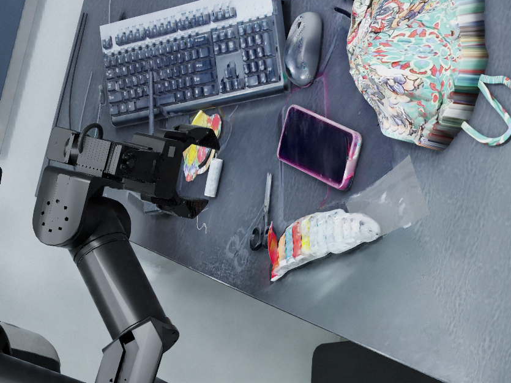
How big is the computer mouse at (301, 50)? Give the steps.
Physical size ≈ 10.5 cm
Edges: (297, 84), (307, 12)
Size in the image = √((307 − 297)² + (84 − 12)²) = 73 px
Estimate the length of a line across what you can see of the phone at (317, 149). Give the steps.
Physical size ≈ 8.5 cm
Edges: (307, 173), (331, 120)
Size in the image = √((331 − 307)² + (173 − 120)²) = 58 px
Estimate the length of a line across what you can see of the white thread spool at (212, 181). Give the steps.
Physical size ≈ 5.6 cm
Edges: (209, 196), (217, 159)
Size in the image = √((217 − 209)² + (196 − 159)²) = 38 px
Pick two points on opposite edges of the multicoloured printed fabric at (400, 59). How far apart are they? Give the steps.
Physical size ≈ 18.8 cm
Edges: (351, 75), (484, 32)
Size in the image = √((484 − 351)² + (75 − 32)²) = 140 px
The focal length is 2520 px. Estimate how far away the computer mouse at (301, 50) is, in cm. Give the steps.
Distance from the camera = focal length × physical size / size in the image = 2520 × 10.5 / 73 = 362.5 cm
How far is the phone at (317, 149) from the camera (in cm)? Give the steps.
Distance from the camera = focal length × physical size / size in the image = 2520 × 8.5 / 58 = 369.3 cm
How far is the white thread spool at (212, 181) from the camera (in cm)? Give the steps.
Distance from the camera = focal length × physical size / size in the image = 2520 × 5.6 / 38 = 371.4 cm
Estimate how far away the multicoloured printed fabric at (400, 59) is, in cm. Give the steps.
Distance from the camera = focal length × physical size / size in the image = 2520 × 18.8 / 140 = 338.4 cm
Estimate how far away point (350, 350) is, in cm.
424.6
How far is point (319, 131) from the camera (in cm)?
354.0
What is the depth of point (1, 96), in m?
4.079
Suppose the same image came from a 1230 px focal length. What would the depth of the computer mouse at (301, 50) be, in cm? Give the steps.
Distance from the camera = focal length × physical size / size in the image = 1230 × 10.5 / 73 = 176.9 cm
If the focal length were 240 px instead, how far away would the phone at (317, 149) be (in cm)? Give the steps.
Distance from the camera = focal length × physical size / size in the image = 240 × 8.5 / 58 = 35.2 cm
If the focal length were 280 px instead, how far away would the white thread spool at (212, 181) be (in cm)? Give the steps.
Distance from the camera = focal length × physical size / size in the image = 280 × 5.6 / 38 = 41.3 cm
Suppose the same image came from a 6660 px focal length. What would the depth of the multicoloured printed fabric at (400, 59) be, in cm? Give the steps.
Distance from the camera = focal length × physical size / size in the image = 6660 × 18.8 / 140 = 894.3 cm
